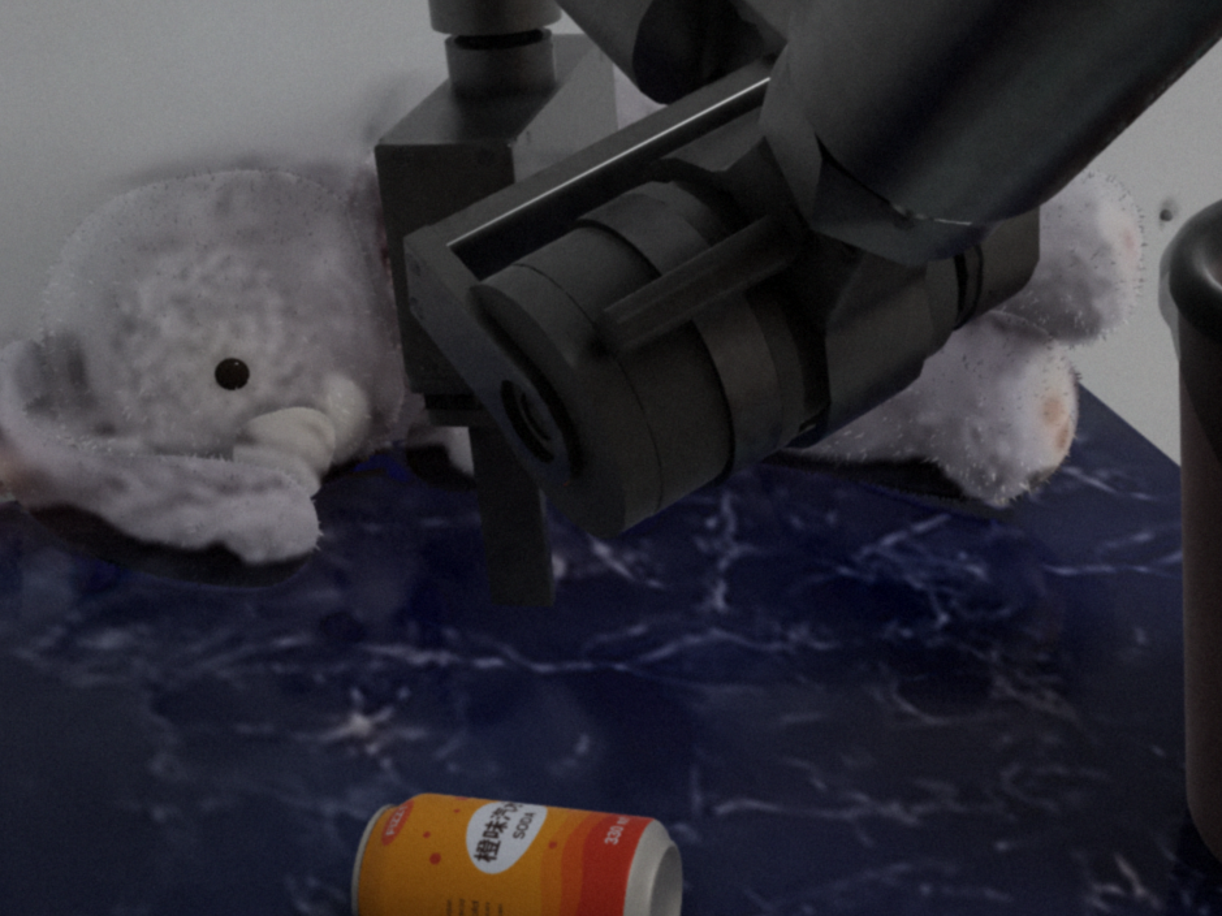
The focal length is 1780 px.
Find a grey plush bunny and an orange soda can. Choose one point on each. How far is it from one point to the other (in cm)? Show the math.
Grey plush bunny: at (216, 432), depth ≈ 98.9 cm
Orange soda can: at (449, 860), depth ≈ 65.7 cm
Difference across the image ≈ 24.4 cm
Depth difference = 98.9 − 65.7 = 33.2 cm
Total distance = √(difference across the image² + depth difference²) = √(24.4² + 33.2²) = 41.2 cm
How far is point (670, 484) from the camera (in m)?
0.376
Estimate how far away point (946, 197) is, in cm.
30.1
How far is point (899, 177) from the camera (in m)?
0.299
